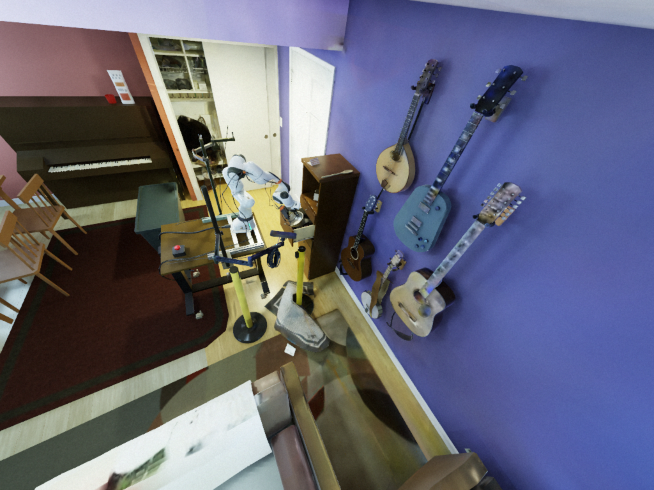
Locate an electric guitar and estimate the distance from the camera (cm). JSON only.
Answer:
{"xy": [419, 214], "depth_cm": 135.3}

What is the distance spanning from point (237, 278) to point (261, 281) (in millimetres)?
931

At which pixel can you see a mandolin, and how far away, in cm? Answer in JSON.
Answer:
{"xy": [402, 170], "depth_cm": 145.6}

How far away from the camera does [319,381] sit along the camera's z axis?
7.045ft

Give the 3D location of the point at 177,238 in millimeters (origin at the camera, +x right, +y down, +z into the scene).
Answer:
(-1346, -55, 2025)

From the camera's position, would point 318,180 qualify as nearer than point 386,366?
Yes

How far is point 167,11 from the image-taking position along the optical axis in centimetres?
125.2

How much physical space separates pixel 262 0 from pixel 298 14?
24.8 cm

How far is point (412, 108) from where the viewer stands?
1273 mm

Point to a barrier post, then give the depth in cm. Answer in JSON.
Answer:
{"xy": [255, 322], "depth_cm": 239.8}

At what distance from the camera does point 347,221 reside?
2.384 metres

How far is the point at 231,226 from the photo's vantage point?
2121mm

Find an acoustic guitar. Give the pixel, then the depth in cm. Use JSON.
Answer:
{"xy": [426, 286], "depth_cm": 140.2}

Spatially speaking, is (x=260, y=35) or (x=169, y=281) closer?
(x=260, y=35)

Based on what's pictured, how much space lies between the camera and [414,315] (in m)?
1.583

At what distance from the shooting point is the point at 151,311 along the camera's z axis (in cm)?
238.4

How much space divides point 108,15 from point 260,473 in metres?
2.727

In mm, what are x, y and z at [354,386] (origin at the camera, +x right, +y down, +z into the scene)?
(267, 1359, 2156)

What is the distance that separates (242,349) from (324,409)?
0.966 m

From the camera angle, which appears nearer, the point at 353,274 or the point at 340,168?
the point at 340,168

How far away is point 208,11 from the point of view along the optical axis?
132.2cm
